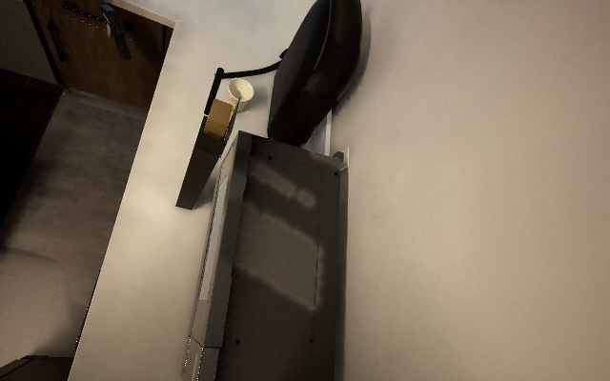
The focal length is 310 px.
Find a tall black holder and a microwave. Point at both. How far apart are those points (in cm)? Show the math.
Tall black holder: at (194, 184), depth ~ 76.4 cm
Microwave: at (264, 250), depth ~ 73.4 cm
Gap across the image ~ 23.3 cm
Depth gap = 76.4 - 73.4 = 3.0 cm
Distance = sqrt(gap across the image**2 + depth gap**2) = sqrt(23.3**2 + 3.0**2) = 23.5 cm
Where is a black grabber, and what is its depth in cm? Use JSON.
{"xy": [110, 16], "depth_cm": 100.2}
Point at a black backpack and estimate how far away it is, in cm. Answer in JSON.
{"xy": [336, 27], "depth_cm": 87.4}
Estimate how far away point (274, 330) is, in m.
0.688
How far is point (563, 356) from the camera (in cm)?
39.6
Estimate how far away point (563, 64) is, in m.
0.475
